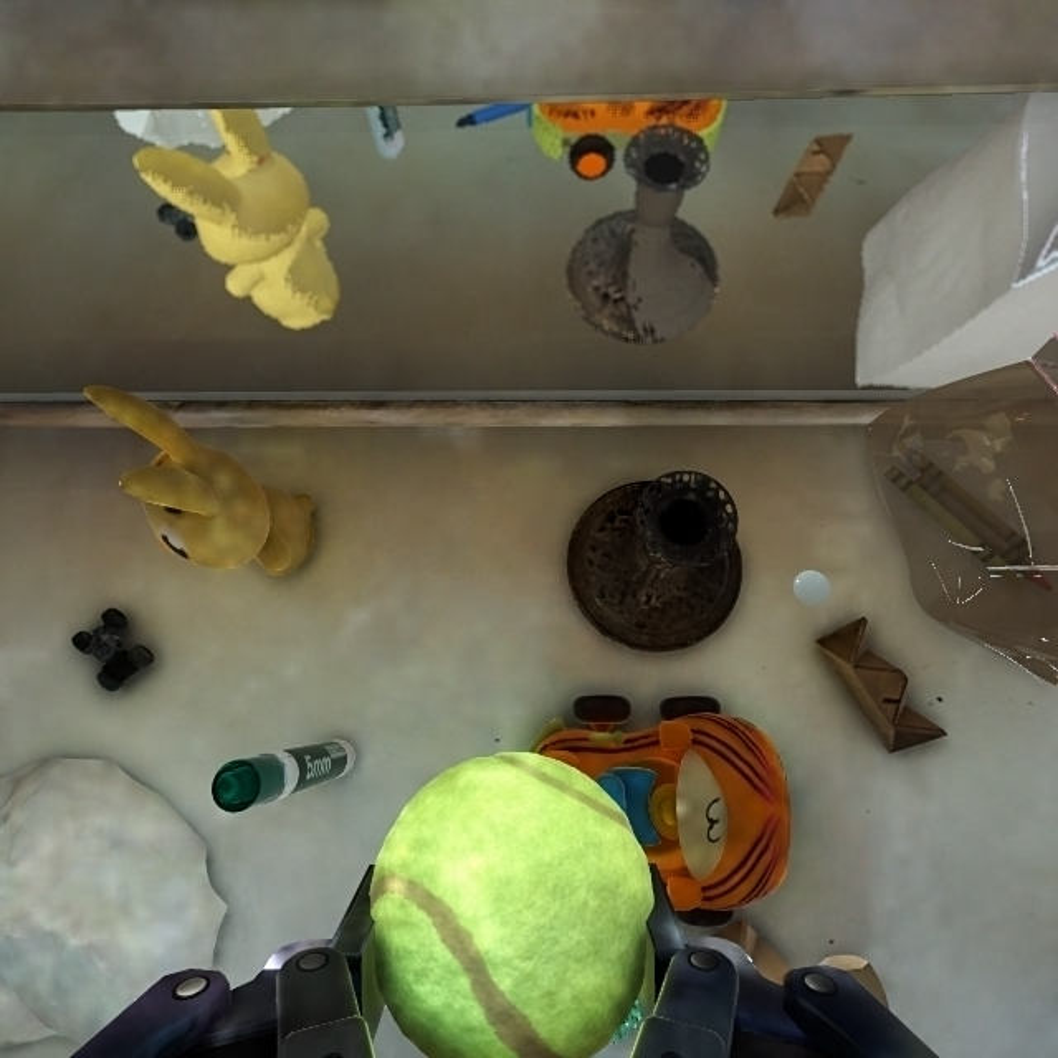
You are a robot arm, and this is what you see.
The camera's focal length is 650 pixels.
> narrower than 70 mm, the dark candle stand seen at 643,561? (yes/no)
no
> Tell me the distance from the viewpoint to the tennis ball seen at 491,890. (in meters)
about 0.122 m
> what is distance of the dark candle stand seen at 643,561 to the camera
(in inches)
about 12.6 in
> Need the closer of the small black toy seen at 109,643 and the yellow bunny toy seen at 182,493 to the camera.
the yellow bunny toy
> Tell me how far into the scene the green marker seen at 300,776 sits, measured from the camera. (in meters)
about 0.252 m
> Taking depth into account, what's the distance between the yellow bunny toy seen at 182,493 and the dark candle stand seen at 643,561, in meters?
about 0.203 m
